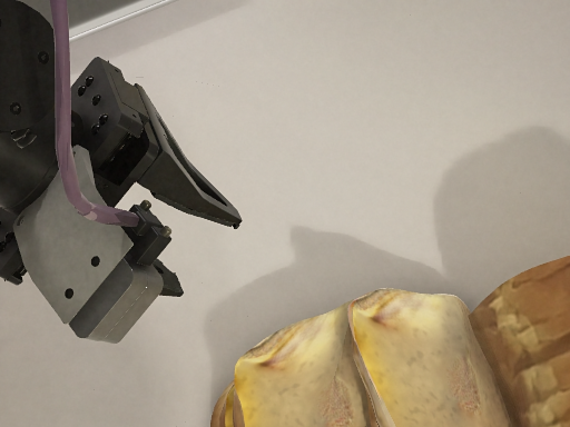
point (262, 355) depth estimate - 3.9 feet
closer: point (527, 394) or point (19, 117) - point (19, 117)
point (252, 387) z-depth - 3.9 feet
point (334, 345) depth value - 4.0 feet
estimated depth of point (449, 363) - 4.0 feet
point (425, 334) depth value - 4.0 feet
